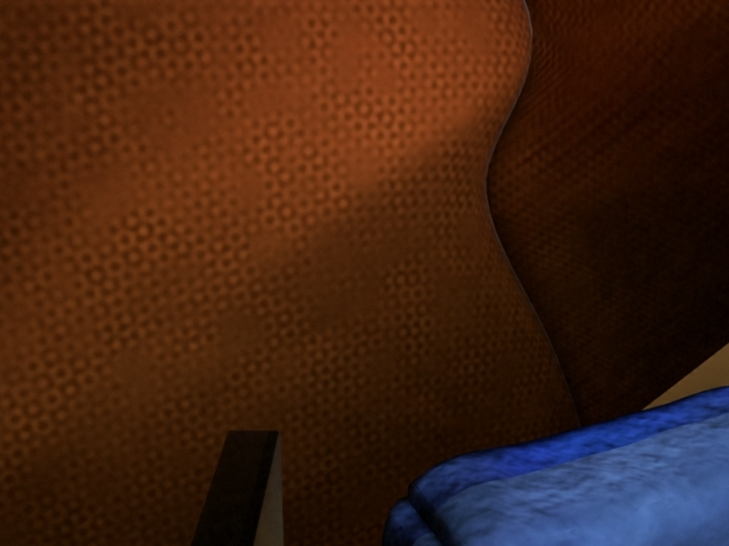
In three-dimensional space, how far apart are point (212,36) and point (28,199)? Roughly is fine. roughly 8 cm
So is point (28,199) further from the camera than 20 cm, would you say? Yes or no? yes
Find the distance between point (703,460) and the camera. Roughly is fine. roughly 14 cm
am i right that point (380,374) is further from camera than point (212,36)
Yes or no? yes
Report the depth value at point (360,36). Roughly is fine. roughly 43 cm
